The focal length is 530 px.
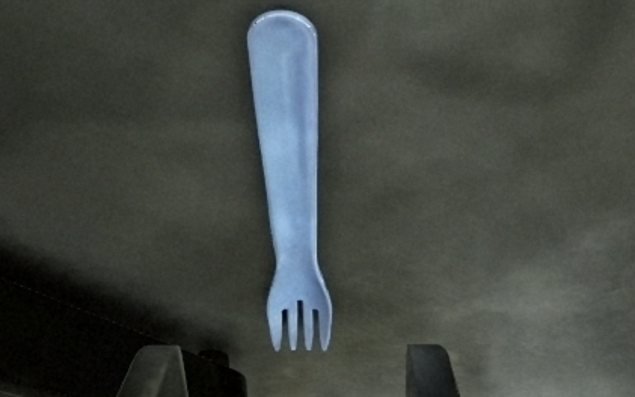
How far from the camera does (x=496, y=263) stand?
211mm

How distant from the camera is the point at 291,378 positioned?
0.320 meters

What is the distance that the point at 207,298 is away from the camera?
23.8cm

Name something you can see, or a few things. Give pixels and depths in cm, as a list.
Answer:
- blue fork (294, 136): 14.7 cm

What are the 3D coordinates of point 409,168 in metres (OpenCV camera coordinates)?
(0.029, -0.011, 0.164)

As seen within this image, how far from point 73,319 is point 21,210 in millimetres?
48

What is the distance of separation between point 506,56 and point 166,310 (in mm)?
185

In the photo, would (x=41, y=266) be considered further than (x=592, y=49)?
Yes

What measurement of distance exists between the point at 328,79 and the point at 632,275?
16.4 centimetres

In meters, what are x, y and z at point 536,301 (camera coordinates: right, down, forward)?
(0.097, 0.043, 0.238)

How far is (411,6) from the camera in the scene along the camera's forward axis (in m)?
0.116

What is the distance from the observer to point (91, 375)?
0.672 ft

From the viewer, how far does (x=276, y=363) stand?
0.988ft

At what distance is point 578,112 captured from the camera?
142 mm

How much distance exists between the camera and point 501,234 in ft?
0.637

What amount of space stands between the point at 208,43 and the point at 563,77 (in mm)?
90
